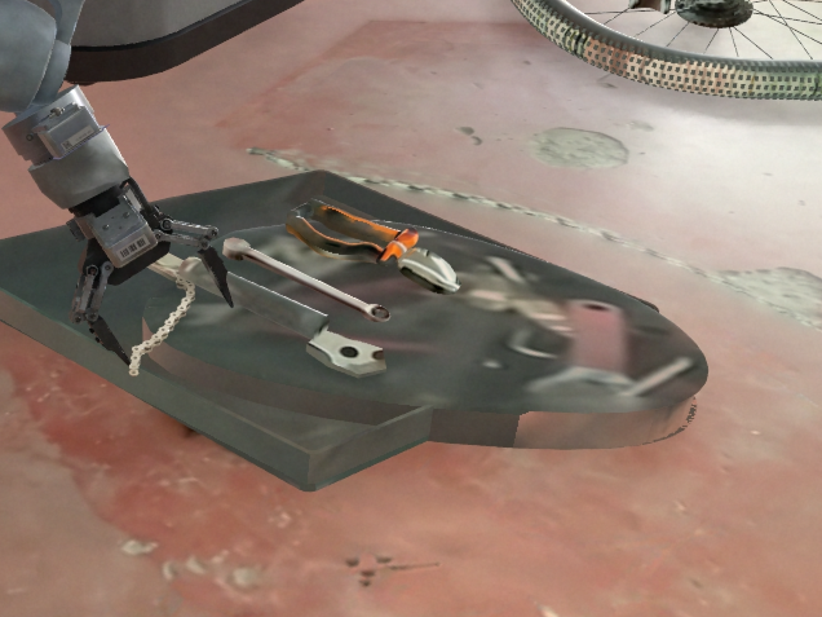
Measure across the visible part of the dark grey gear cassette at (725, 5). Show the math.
Real span ≈ 11.8 cm
Endpoints: (674, 5), (753, 5)
Span in pixels = 753 - 674 = 79 px
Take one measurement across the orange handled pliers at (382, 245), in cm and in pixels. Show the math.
Real span ≈ 18.2 cm
Endpoints: (287, 214), (452, 269)
Span in pixels = √((452 - 287)² + (269 - 214)²) = 174 px
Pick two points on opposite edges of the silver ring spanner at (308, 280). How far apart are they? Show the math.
Real span ≈ 19.2 cm
Endpoints: (223, 243), (390, 316)
Span in pixels = √((390 - 223)² + (316 - 243)²) = 182 px
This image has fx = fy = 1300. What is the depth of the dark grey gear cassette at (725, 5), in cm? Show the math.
Depth = focal length · real span / span in pixels = 1300 · 11.8 / 79 = 194.2 cm
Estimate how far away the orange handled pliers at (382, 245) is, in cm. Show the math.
Depth = focal length · real span / span in pixels = 1300 · 18.2 / 174 = 136.0 cm
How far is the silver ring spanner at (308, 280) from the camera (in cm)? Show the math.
Depth = focal length · real span / span in pixels = 1300 · 19.2 / 182 = 137.1 cm
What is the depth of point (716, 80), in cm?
184.2
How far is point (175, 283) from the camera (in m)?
1.30
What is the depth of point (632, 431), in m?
1.21
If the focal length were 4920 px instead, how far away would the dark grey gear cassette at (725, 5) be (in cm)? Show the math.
Depth = focal length · real span / span in pixels = 4920 · 11.8 / 79 = 734.9 cm
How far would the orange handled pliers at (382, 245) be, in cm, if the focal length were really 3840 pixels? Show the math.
Depth = focal length · real span / span in pixels = 3840 · 18.2 / 174 = 401.7 cm
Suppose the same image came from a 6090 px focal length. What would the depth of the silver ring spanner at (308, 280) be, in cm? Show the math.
Depth = focal length · real span / span in pixels = 6090 · 19.2 / 182 = 642.5 cm
